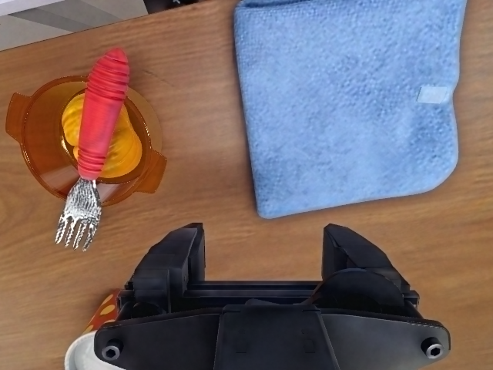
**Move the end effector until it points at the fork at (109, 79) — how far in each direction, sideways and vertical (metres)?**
left: 0.085, up: 0.078

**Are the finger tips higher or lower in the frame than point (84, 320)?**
higher

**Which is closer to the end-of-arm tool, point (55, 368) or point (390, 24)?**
point (390, 24)

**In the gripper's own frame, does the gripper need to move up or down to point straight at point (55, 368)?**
down

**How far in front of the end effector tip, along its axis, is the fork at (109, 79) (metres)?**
0.059

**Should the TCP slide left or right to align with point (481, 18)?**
right

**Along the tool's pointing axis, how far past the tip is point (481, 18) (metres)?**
0.106

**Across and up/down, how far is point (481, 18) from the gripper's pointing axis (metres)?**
right: 0.151, up: 0.120

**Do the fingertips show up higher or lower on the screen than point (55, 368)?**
higher

